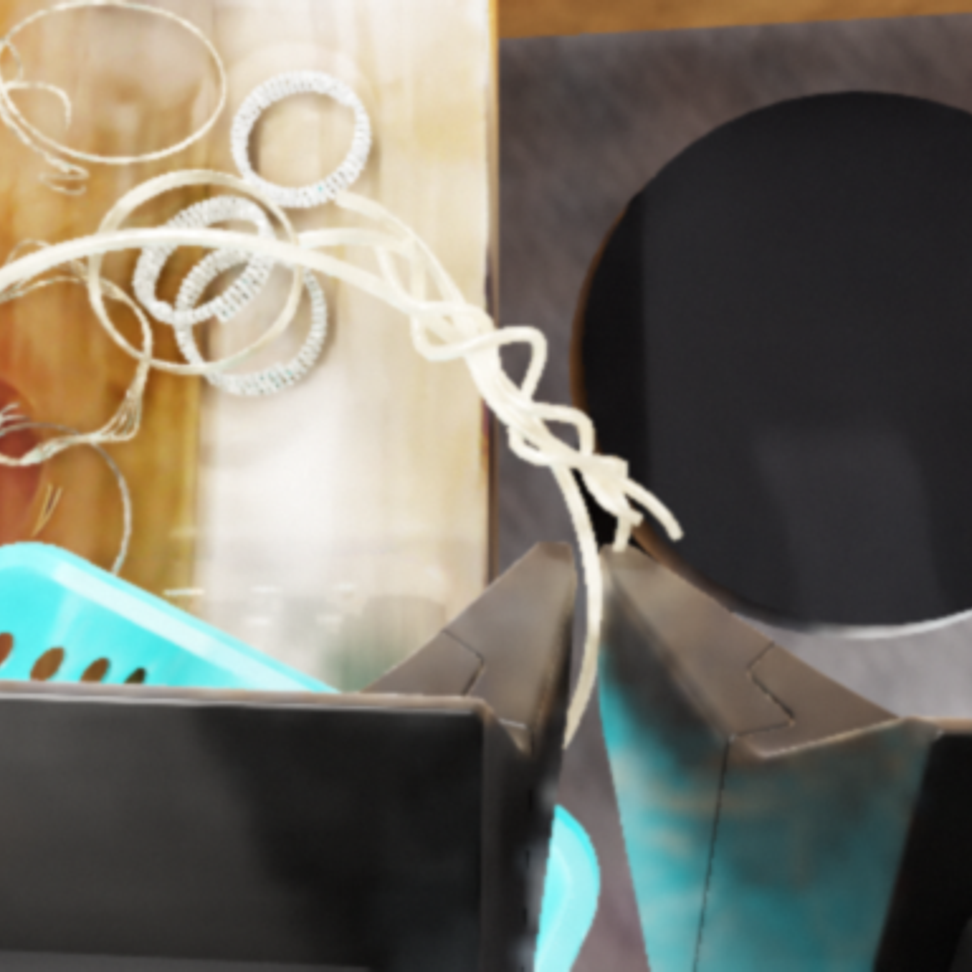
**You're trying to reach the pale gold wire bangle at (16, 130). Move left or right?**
left

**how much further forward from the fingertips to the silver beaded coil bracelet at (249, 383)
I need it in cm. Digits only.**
25.0

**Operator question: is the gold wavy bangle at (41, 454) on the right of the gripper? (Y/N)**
N

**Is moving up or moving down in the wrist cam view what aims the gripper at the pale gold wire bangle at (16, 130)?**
up

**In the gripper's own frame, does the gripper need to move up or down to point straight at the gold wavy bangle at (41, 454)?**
down

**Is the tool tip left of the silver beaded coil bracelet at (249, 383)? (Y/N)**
N

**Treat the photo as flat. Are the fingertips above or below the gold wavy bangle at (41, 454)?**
below

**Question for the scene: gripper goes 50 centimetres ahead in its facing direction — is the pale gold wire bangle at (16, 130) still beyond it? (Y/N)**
N

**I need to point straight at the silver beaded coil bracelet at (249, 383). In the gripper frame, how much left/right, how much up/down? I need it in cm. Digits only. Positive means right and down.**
[-12.6, 4.2]

